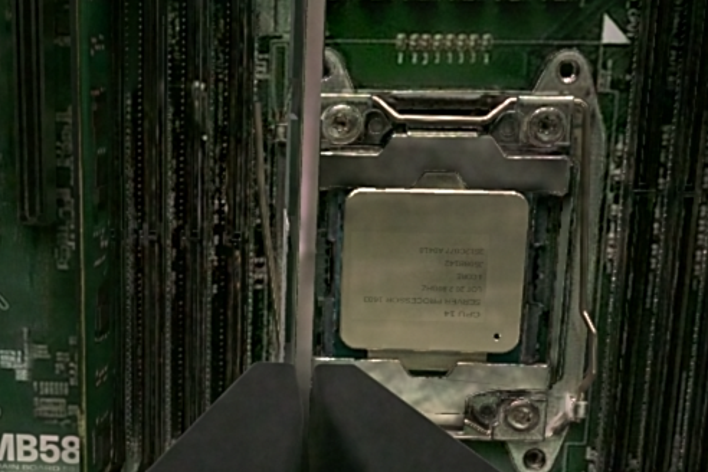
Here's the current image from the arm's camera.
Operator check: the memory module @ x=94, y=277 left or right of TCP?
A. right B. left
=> B. left
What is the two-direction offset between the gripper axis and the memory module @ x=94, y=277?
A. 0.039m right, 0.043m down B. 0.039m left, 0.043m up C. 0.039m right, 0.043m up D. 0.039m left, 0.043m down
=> D. 0.039m left, 0.043m down
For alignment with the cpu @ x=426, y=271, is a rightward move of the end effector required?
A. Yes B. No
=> A. Yes
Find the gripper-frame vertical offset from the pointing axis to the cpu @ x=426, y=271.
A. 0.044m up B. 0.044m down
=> B. 0.044m down
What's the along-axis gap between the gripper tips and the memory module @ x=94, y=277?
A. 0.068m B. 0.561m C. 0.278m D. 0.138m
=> D. 0.138m
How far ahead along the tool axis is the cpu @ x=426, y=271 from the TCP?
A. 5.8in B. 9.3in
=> A. 5.8in
